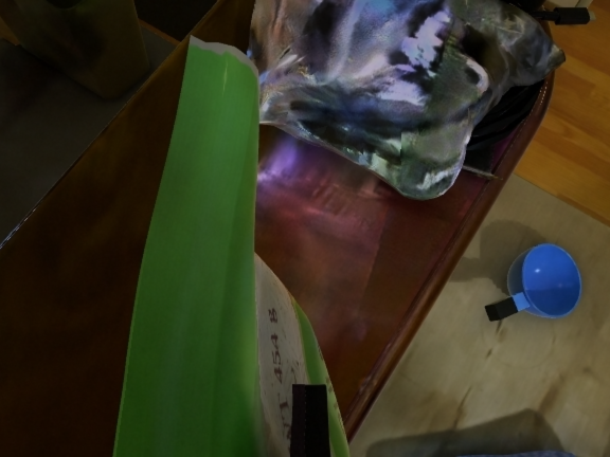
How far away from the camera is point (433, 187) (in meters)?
0.320

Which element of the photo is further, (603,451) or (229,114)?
(603,451)

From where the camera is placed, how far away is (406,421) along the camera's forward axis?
0.466 meters

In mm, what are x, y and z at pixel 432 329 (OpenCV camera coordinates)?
(121, 96, 492)

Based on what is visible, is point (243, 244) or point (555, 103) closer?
point (243, 244)

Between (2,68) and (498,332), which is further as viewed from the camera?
(2,68)

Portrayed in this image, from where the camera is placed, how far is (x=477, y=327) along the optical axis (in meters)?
0.492

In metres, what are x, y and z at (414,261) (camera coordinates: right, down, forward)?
(0.075, 0.023, 0.354)

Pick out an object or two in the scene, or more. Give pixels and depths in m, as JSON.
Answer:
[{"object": "blue container", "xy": [549, 289], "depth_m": 0.498}]

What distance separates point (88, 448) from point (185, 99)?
30.1cm

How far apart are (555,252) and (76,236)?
1.365 feet

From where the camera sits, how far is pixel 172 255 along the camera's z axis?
8.1 centimetres

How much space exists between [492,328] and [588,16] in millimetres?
277

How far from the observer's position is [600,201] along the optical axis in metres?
1.486

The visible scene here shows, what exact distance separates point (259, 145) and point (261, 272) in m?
0.262

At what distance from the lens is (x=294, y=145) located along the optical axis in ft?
1.256

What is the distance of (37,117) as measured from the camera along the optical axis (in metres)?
1.052

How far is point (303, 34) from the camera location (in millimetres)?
336
